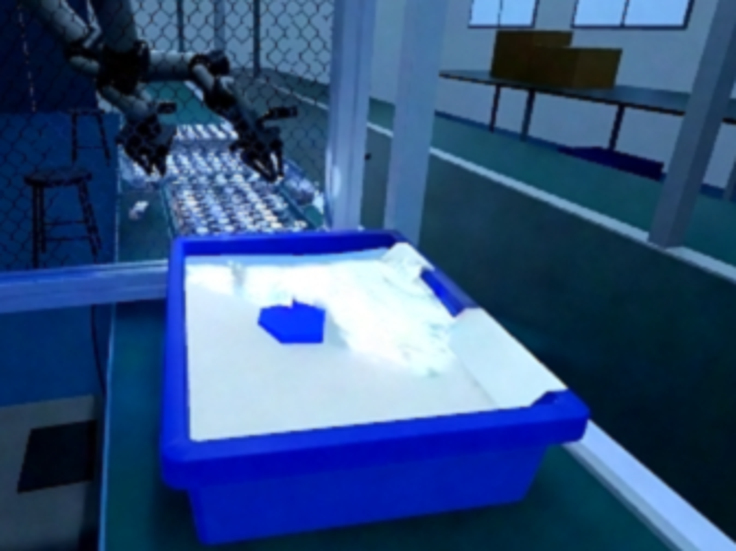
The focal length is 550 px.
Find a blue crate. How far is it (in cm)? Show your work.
Position in the image: (435, 412)
Endpoints: (161, 391), (556, 376)
Size in the image = √((556 − 161)² + (391 − 376)²) = 395 px
Actual size ≈ 30.9 cm
Depth = focal length × actual size / size in the image = 550 × 30.9 / 395 = 43.0 cm
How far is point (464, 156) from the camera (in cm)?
174.6
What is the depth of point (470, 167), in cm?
160.0
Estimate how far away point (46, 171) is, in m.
2.624
